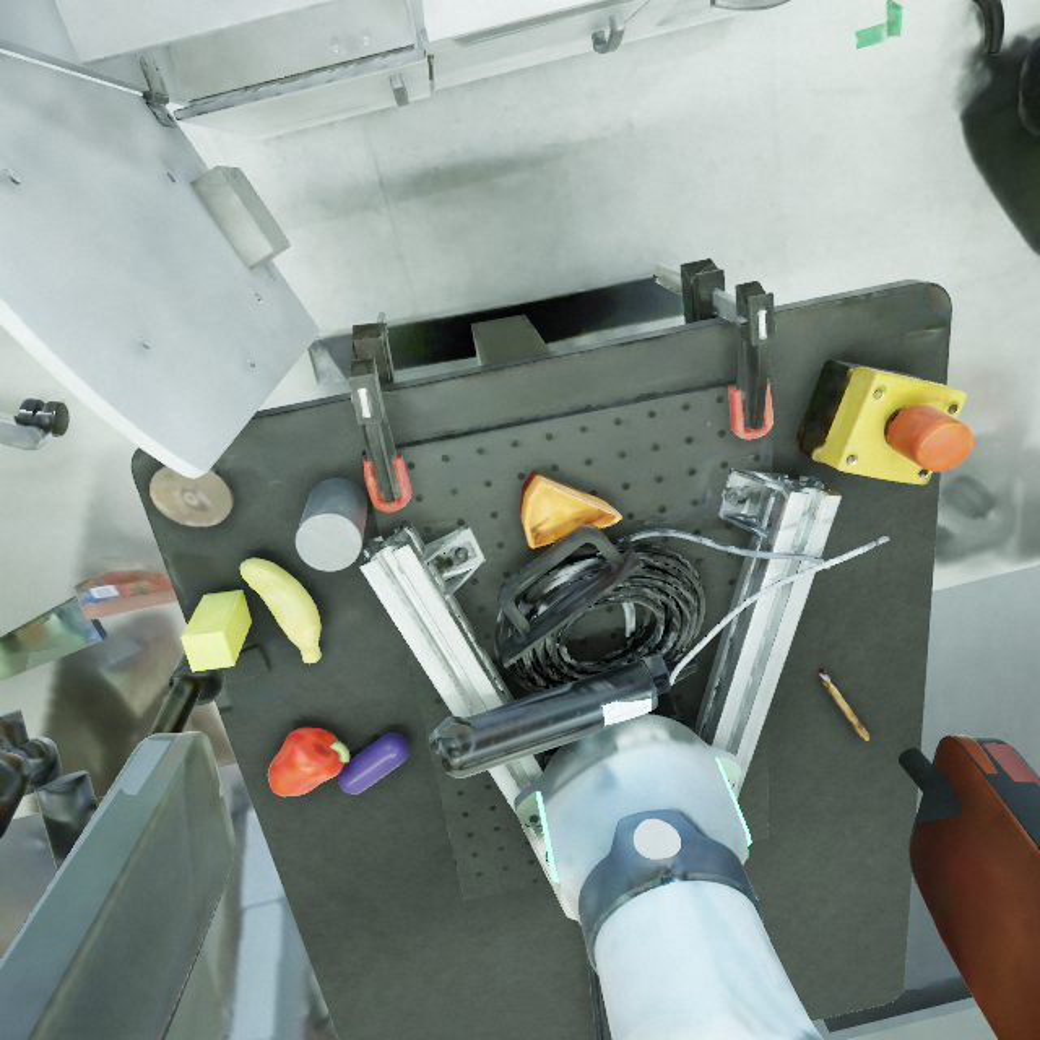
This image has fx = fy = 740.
What's the grasp width for the gray cylinder seen at (x=327, y=520) in centimeters? Just the number.
=> 4.3
Which lies at the greater depth: the long black cylinder seen at (x=480, y=748) or the white toy door seen at (x=129, y=335)?
=> long black cylinder
